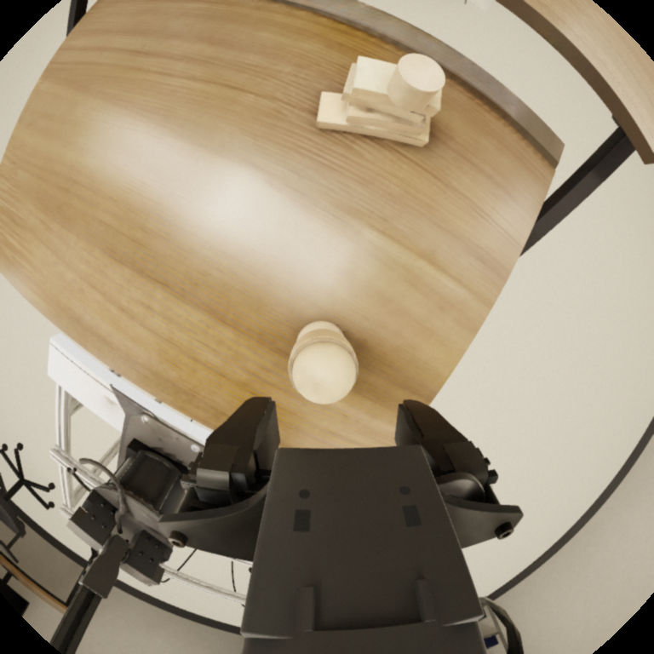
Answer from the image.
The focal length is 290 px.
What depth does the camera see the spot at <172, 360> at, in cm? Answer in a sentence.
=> The spot at <172, 360> sits 24.2 cm from the camera.
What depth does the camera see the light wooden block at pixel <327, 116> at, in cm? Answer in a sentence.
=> The light wooden block at pixel <327, 116> sits 18.3 cm from the camera.
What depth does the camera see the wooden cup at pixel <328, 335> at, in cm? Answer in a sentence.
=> The wooden cup at pixel <328, 335> sits 18.9 cm from the camera.
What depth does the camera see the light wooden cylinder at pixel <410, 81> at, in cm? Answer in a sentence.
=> The light wooden cylinder at pixel <410, 81> sits 11.6 cm from the camera.
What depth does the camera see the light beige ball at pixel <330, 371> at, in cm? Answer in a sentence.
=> The light beige ball at pixel <330, 371> sits 16.8 cm from the camera.
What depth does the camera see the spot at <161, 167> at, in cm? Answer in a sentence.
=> The spot at <161, 167> sits 19.7 cm from the camera.
